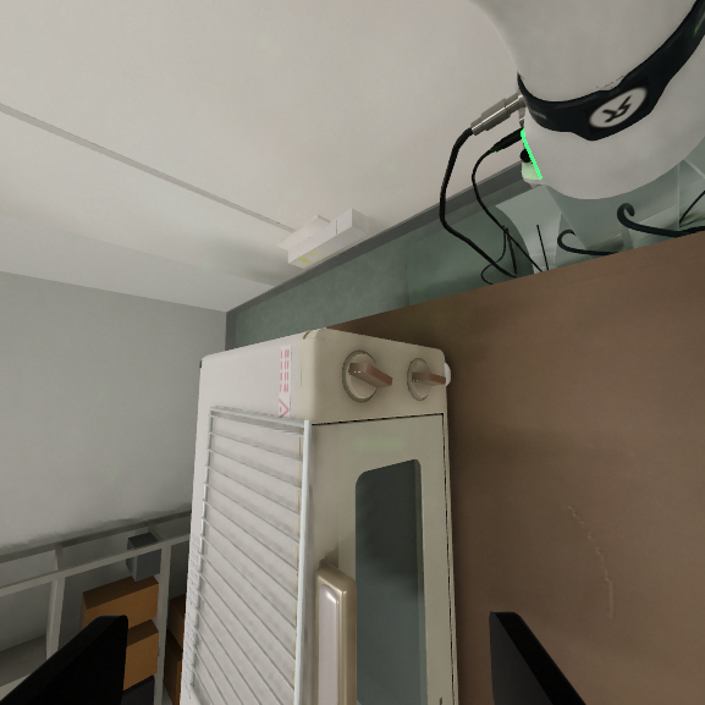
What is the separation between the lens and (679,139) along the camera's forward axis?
285 mm

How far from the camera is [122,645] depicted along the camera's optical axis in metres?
0.07

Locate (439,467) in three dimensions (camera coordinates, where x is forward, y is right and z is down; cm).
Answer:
(30.8, 8.4, 11.4)

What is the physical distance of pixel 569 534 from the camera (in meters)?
0.25

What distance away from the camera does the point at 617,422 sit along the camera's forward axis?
238 mm

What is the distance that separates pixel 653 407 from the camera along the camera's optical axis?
225 mm

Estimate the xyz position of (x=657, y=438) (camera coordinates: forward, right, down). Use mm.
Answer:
(221, 215, 61)

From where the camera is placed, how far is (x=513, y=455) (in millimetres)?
287

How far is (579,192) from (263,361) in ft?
1.26

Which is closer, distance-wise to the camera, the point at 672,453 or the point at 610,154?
the point at 672,453

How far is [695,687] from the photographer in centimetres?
19.8

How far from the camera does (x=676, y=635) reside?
206mm

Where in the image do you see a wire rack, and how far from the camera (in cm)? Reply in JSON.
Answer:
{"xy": [303, 578], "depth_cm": 19.3}

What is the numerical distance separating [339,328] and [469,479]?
0.27 meters

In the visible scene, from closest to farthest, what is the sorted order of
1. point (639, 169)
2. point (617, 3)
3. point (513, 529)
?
point (617, 3) → point (513, 529) → point (639, 169)

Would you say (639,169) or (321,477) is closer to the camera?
(321,477)

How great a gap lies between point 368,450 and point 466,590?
19.8 centimetres
